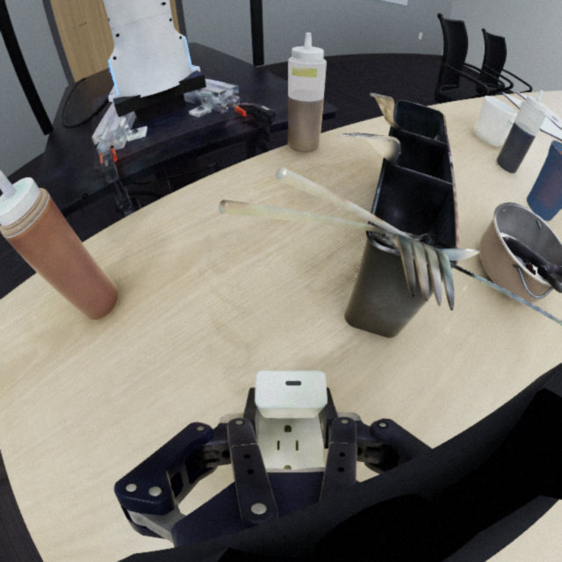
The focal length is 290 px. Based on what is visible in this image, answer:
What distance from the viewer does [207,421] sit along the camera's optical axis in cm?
20.9

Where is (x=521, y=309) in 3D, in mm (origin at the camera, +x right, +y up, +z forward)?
(278, -33, 258)

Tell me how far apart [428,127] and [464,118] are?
39.0cm

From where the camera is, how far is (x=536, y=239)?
11.01 inches

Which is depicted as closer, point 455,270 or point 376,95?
point 376,95

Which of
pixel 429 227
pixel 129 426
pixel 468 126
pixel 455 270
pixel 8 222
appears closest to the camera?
pixel 8 222

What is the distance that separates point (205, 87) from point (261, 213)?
508mm

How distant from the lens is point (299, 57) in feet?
0.920

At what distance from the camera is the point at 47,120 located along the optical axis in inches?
19.97

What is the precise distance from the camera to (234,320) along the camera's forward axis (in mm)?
258

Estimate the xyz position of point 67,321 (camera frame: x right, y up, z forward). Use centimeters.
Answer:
(-22.9, -4.4, 25.3)

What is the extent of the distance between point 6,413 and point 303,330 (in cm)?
33.4

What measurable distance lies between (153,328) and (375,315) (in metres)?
0.197

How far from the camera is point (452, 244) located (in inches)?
6.68

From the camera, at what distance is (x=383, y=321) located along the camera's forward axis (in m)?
0.226

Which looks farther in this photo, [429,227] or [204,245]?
[204,245]

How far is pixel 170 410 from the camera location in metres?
0.213
